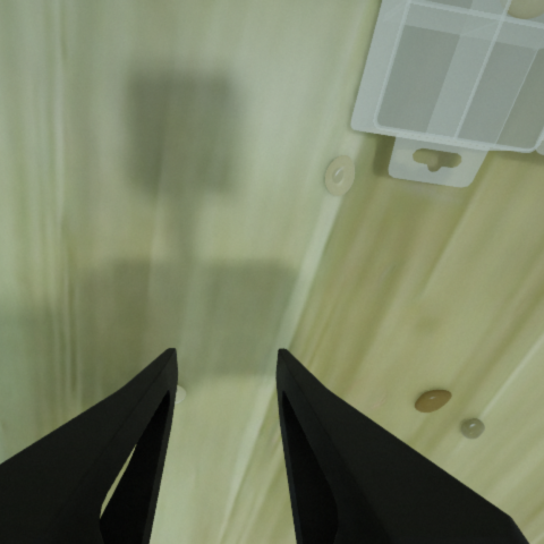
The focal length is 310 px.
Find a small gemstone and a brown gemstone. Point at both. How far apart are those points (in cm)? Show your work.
Small gemstone: pixel (343, 167), depth ≈ 12.6 cm
Brown gemstone: pixel (427, 399), depth ≈ 18.3 cm
Gap in the image plane ≈ 13.7 cm
Depth gap = 18.3 − 12.6 = 5.7 cm
Total distance = √(gap in the image plane² + depth gap²) = √(13.7² + 5.7²) = 14.8 cm
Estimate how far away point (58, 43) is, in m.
0.112
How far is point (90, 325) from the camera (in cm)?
16.3
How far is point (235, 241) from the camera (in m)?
0.145
